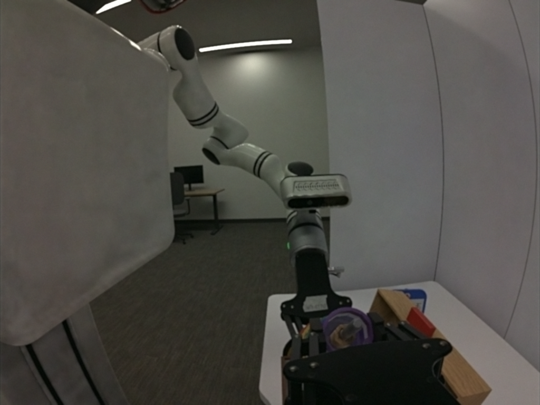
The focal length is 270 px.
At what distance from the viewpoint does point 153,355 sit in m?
1.428

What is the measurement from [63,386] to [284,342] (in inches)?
19.11

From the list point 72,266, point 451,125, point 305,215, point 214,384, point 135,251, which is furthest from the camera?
point 214,384

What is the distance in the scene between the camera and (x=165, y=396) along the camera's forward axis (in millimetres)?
1088

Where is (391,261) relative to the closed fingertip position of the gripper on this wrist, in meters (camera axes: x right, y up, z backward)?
(0.359, -0.111, -0.659)

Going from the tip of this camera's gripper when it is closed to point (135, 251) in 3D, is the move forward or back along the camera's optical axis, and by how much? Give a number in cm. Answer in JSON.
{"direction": "forward", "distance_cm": 5.1}

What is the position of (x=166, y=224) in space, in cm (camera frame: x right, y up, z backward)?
(-12.0, -2.5, -29.3)

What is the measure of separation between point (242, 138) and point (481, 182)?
0.655 metres

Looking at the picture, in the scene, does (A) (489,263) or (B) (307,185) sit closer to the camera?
(B) (307,185)

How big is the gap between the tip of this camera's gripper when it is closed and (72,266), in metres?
0.199

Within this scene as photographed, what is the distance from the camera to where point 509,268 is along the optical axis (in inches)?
17.96

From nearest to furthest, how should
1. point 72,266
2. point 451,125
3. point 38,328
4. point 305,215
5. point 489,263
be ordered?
point 38,328, point 72,266, point 305,215, point 489,263, point 451,125

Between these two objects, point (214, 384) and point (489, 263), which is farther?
point (214, 384)

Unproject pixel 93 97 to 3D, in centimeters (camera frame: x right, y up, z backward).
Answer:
(-13.7, 8.1, -16.4)

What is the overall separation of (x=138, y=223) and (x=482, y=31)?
2.833 feet

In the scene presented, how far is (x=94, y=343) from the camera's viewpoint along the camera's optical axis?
13.24 inches

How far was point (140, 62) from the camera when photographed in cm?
22.4

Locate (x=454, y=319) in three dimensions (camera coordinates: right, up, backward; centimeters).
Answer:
(50.4, -32.1, -56.1)

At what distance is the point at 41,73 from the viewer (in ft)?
0.356

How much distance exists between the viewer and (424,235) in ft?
2.667

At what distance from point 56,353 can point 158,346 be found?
5.123 ft

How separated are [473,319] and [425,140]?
0.580 meters

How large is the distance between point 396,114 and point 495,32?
1.383 feet

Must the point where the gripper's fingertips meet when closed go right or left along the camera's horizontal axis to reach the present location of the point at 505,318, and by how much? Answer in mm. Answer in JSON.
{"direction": "right", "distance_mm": 536}

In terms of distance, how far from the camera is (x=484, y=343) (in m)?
0.434

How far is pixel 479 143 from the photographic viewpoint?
0.569m

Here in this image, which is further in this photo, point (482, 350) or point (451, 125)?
point (451, 125)
